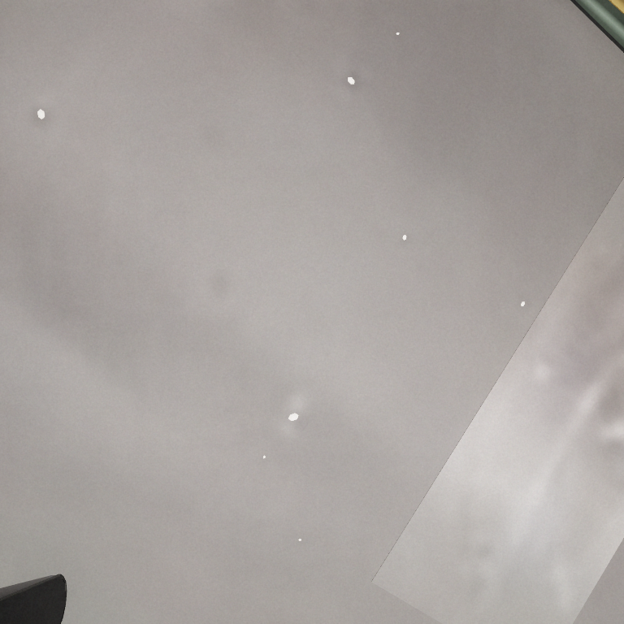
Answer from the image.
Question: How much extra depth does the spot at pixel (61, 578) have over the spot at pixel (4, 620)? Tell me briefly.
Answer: The spot at pixel (61, 578) is farther by 20 mm.

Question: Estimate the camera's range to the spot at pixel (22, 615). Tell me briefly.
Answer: That's 95 mm.

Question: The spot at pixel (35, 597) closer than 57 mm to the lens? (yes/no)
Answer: No.

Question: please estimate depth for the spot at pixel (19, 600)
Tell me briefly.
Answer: 94 mm.

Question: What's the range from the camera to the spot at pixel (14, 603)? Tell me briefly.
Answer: It's 92 mm away.

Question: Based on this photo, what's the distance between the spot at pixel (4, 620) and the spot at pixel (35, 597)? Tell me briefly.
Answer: That's roughly 10 mm.

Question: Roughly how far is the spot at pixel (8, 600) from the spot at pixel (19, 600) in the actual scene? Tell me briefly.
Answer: approx 4 mm

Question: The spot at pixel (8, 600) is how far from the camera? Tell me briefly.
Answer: 91 mm from the camera.

